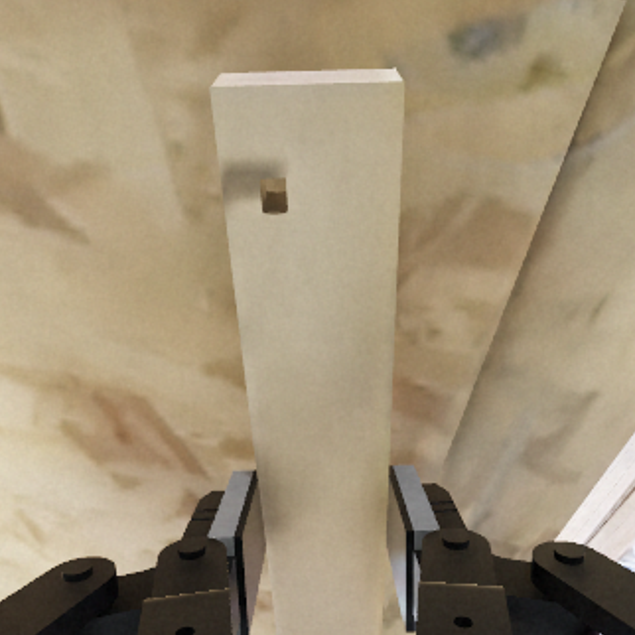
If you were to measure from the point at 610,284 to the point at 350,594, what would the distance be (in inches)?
4.82

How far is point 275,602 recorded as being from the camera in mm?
165

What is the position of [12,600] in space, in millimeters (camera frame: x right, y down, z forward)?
(-48, 44, 95)

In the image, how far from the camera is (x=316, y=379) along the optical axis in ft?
0.423

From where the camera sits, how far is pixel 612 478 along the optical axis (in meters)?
1.204

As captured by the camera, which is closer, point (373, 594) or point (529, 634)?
point (529, 634)

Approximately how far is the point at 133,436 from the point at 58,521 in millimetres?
53

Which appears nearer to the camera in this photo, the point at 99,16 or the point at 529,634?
the point at 529,634

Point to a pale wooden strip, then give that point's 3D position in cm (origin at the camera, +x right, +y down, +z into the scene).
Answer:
[318,344], at (0.0, 0.6, 12.5)

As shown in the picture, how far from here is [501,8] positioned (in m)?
0.153

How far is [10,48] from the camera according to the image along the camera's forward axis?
157 mm

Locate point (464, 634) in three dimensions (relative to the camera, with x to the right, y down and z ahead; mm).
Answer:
(19, 40, 75)

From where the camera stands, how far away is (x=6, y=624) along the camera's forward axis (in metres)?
0.089

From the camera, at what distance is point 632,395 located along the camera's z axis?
213 millimetres

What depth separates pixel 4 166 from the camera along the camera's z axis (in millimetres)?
169

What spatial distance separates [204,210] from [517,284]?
0.318ft

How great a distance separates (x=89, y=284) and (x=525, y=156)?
12.6 cm

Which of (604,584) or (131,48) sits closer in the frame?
(604,584)
